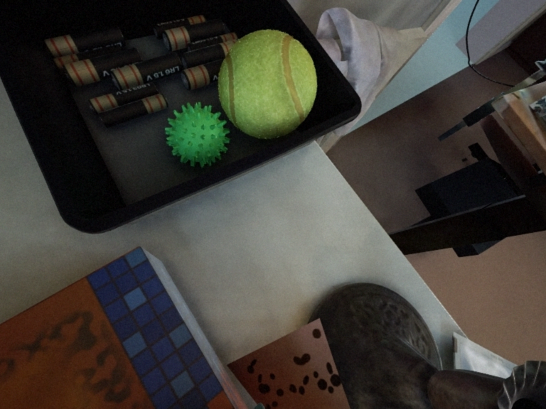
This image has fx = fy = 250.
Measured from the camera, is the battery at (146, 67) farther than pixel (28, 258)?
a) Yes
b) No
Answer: a
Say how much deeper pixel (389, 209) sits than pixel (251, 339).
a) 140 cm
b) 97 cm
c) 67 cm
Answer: a
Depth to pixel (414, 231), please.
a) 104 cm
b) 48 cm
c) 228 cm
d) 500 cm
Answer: a
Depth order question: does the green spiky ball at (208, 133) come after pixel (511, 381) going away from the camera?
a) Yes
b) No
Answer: a
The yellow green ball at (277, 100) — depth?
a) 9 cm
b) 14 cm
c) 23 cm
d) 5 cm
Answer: b
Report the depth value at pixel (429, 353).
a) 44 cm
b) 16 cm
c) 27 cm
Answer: b
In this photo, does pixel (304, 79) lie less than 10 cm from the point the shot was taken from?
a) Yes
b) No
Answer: b
